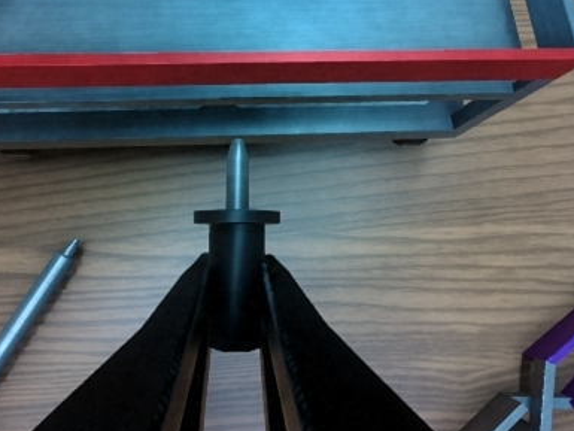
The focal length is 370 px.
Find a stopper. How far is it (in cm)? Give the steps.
Location: (233, 303)
Endpoints: (237, 138), (237, 351)
Size in the image = 351 - 138 = 213 px
True size ≈ 4.8 cm
Depth = focal length * true size / size in the image = 370 * 4.8 / 213 = 8.3 cm
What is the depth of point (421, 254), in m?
0.20
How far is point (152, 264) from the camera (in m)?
0.20
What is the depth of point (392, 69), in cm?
11.9
